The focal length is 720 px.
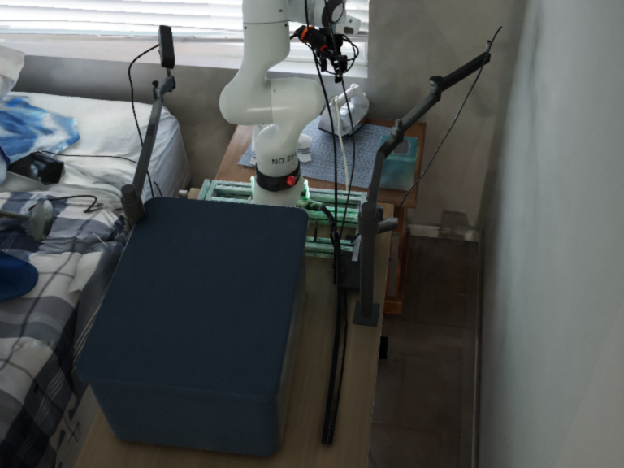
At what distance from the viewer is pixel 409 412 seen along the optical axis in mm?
2368

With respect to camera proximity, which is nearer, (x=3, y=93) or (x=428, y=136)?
(x=3, y=93)

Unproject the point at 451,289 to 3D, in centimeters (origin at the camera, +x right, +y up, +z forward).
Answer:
(53.4, -21.3, 274.2)

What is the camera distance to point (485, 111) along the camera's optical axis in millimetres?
2503

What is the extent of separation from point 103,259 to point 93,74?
0.984 meters

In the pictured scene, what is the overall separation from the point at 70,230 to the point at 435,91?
3.680 feet

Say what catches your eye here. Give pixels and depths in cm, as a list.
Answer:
- plastic storage tub [190,309]: 144.4 cm

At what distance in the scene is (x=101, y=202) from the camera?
2.193 metres

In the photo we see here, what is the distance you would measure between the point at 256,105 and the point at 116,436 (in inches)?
32.03

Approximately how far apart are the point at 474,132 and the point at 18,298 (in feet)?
5.287

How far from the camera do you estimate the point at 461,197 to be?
279.4cm

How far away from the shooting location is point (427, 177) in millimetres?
2755

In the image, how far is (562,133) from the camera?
1.320m

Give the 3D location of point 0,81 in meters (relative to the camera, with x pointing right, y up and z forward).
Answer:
(-1.027, 0.502, 2.359)

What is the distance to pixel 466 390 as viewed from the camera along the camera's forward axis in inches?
95.29

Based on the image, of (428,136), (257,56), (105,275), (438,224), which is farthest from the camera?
(438,224)

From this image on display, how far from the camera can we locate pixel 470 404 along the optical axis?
2382mm

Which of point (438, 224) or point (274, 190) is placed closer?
point (274, 190)
